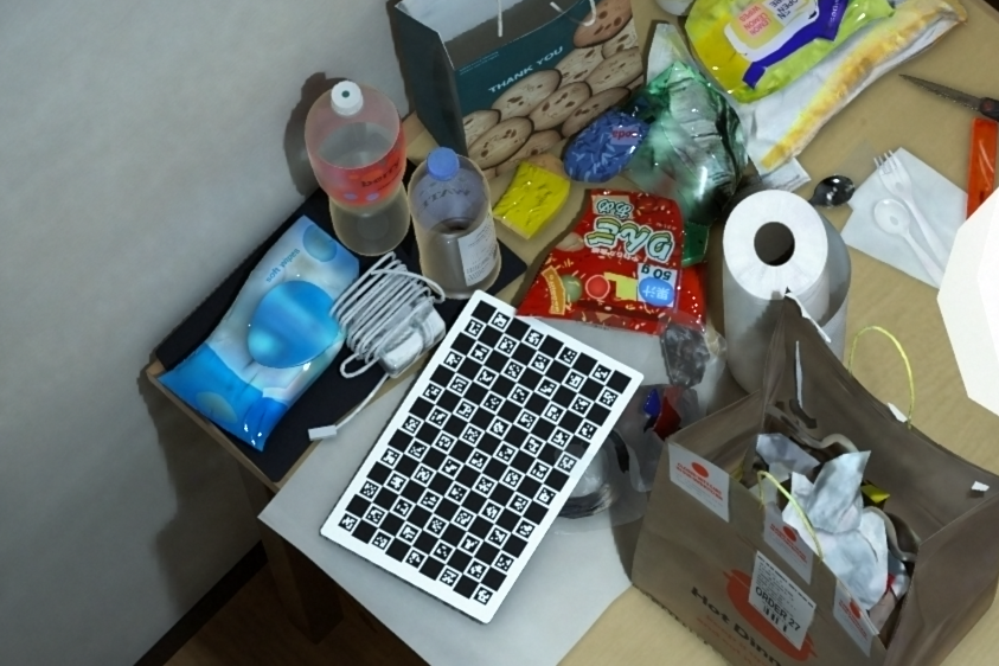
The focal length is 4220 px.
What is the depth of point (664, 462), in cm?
390.4
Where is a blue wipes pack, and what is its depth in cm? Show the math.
Location: (300, 292)
Endpoints: (207, 417), (345, 249)
Apparent size = √((345 − 207)² + (417 − 249)²) = 217 px
Physical size ≈ 22.8 cm
Depth = focal length × physical size / apparent size = 4220 × 22.8 / 217 = 443.4 cm
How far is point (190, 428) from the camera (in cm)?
457.7
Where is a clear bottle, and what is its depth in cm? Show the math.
Location: (354, 167)
Endpoints: (316, 178), (406, 158)
Apparent size = √((406 − 316)² + (178 − 158)²) = 92 px
Physical size ≈ 9.2 cm
Depth = focal length × physical size / apparent size = 4220 × 9.2 / 92 = 422.0 cm
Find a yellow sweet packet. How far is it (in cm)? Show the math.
Location: (539, 190)
Endpoints: (512, 182), (560, 209)
Apparent size = √((560 − 512)² + (209 − 182)²) = 55 px
Physical size ≈ 5.9 cm
Depth = focal length × physical size / apparent size = 4220 × 5.9 / 55 = 452.7 cm
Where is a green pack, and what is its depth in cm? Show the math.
Location: (691, 139)
Endpoints: (625, 101), (740, 179)
Apparent size = √((740 − 625)² + (179 − 101)²) = 139 px
Physical size ≈ 14.4 cm
Depth = focal length × physical size / apparent size = 4220 × 14.4 / 139 = 437.2 cm
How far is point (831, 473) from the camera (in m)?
4.001
